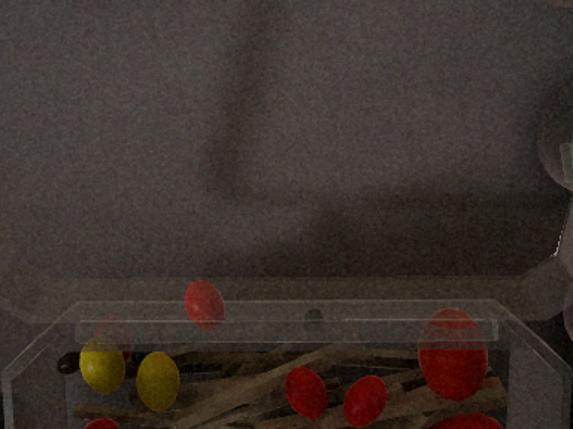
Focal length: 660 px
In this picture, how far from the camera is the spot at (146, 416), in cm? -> about 10 cm
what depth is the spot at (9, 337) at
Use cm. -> about 12 cm
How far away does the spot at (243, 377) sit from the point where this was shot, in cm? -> about 10 cm
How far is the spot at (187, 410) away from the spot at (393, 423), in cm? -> about 3 cm
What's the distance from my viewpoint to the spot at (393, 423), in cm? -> about 10 cm
